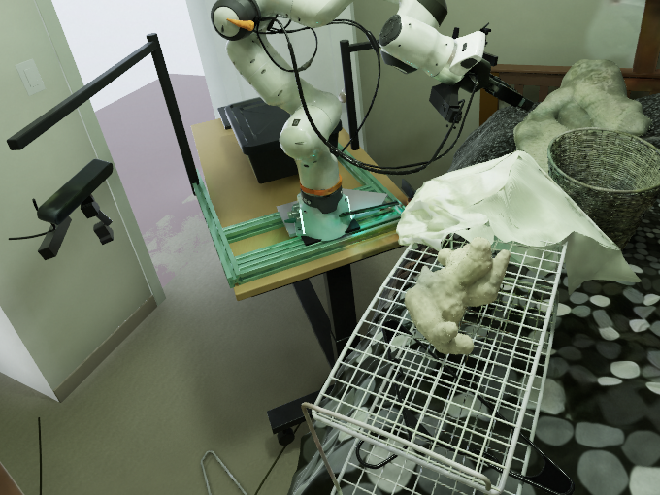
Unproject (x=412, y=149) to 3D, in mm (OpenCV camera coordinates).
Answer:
(452, -546, 2713)

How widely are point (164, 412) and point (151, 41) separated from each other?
4.637 ft

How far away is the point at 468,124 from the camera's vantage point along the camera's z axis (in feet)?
8.129

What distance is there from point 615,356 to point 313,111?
880 mm

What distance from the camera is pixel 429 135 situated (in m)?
2.612

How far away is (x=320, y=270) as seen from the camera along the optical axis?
144.6cm

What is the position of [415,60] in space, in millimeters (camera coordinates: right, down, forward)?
(172, -378, 973)

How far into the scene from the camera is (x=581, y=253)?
92.7 centimetres

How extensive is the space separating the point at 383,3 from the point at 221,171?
115.1cm

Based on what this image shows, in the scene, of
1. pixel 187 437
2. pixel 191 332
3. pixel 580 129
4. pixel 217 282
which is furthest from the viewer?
pixel 217 282

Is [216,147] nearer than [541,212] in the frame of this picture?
No

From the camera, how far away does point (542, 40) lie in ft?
6.824

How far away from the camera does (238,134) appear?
1693 millimetres

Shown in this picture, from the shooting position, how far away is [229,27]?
3.541 feet

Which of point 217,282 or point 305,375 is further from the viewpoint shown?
point 217,282

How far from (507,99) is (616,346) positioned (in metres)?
0.600

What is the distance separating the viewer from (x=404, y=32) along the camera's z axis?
938 millimetres
